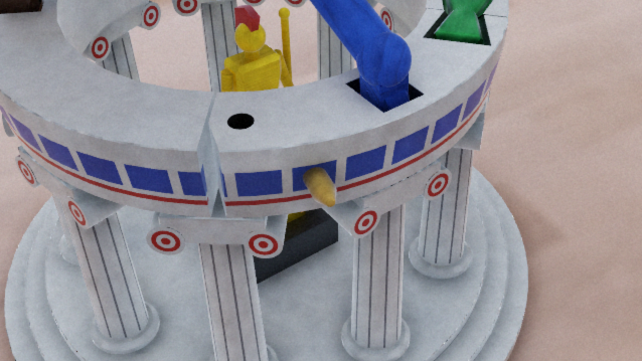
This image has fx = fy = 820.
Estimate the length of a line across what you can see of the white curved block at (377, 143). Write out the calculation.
Actual size ≈ 3.7 cm
Opposite edges: (348, 71), (393, 183)
Apparent size = √((393 − 348)² + (183 − 71)²) = 121 px
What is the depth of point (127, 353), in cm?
32.1
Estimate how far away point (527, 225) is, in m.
0.400
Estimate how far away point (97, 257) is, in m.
0.287
